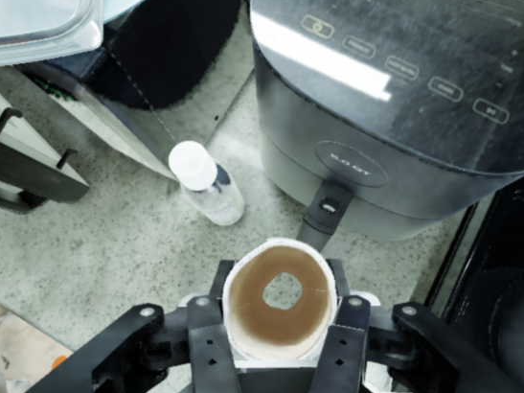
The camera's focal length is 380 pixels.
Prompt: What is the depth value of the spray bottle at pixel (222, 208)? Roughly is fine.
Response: About 0.43m.

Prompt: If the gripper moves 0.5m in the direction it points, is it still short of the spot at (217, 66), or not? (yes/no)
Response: No.

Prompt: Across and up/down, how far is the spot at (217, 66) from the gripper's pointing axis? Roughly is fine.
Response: Left 0.08m, up 0.11m.

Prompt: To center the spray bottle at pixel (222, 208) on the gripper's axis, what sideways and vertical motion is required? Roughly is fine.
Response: Left 0.07m, down 0.04m.

